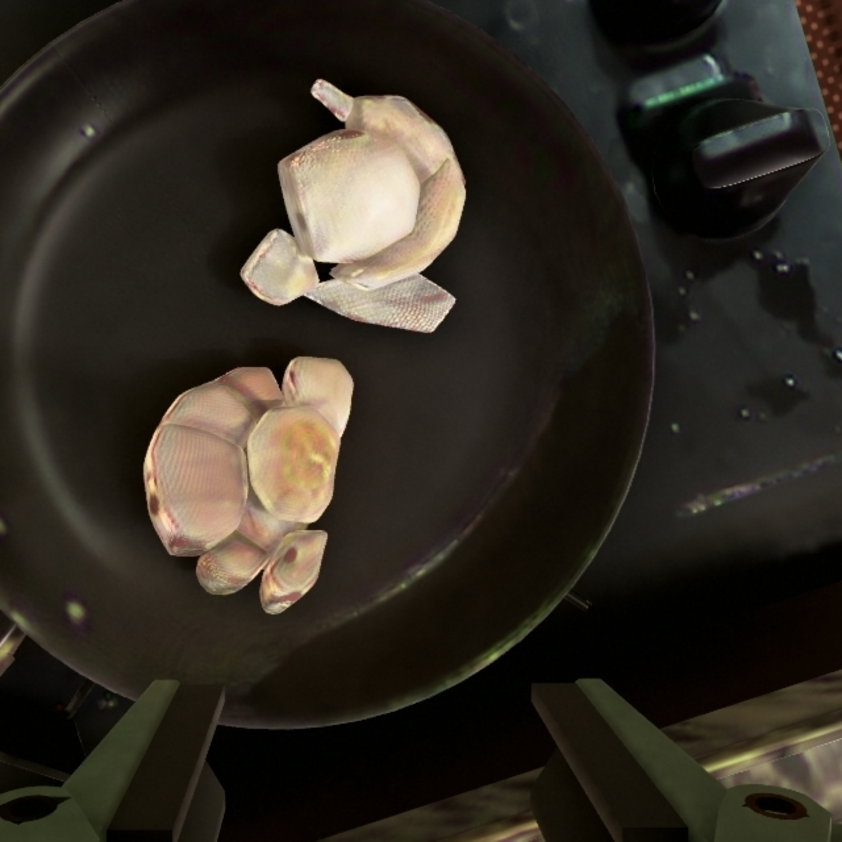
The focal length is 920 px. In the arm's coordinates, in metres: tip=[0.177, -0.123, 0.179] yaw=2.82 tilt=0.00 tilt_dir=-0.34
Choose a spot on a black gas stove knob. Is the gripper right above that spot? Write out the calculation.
Black gas stove knob: pixel (703, 149)
Spot straight below the gripper: (362, 599)
Gap right in the picture ≈ 0.097 m
Gap up in the picture ≈ 0.126 m
Picture right, in the arm's axes = (cos(yaw), sin(yaw)) = (cos(2.82), sin(2.82)) = (-0.949, 0.316)
Picture up, in the arm's axes = (-sin(yaw), cos(yaw)) = (-0.316, -0.949)
Move = gap right × picture right + gap up × picture up = 0.097 × (-0.949, 0.316) + 0.126 × (-0.316, -0.949) = (-0.132, -0.089) m
New position = tip + move = (0.177, -0.123) + (-0.132, -0.089) = (0.045, -0.212) m
Length of the move = √((-0.132)² + (-0.089)²) = 0.159 m
Lined up (within 0.02 m)? 0.159 ≥ 0.02, so no
